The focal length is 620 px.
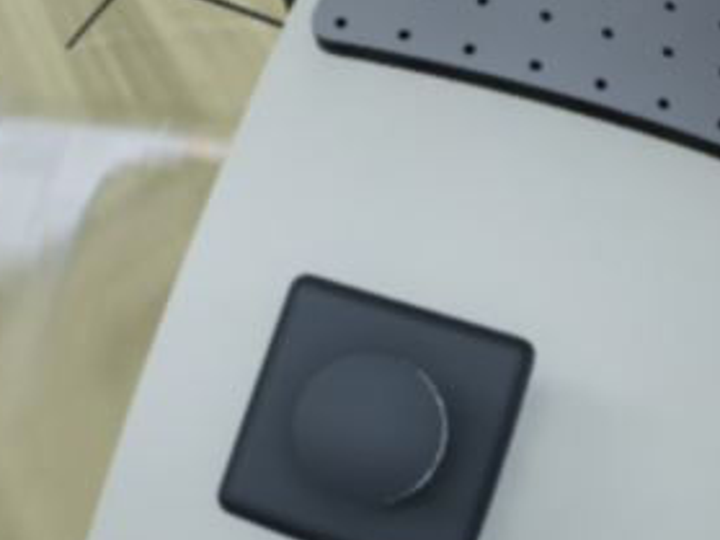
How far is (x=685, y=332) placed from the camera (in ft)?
0.752

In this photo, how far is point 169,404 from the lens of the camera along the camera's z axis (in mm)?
241

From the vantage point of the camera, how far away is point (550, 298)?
239 mm

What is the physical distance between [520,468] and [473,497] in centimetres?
6.3

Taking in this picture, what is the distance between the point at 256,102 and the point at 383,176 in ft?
0.232

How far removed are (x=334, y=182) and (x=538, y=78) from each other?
0.327ft

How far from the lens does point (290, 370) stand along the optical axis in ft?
0.596

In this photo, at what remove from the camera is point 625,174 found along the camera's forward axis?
0.250m

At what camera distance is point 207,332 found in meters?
0.248

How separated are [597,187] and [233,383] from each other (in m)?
0.172

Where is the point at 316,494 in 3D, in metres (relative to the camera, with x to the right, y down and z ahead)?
(-0.012, 0.065, 0.171)

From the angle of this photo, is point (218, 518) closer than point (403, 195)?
Yes

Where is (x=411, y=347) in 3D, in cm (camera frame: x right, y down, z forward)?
(1.5, 2.3, 18.0)

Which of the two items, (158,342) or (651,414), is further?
(158,342)

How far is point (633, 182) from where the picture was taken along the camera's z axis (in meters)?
0.248

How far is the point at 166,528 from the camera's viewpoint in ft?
0.745

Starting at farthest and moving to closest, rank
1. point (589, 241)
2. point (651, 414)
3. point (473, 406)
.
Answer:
point (589, 241) → point (651, 414) → point (473, 406)
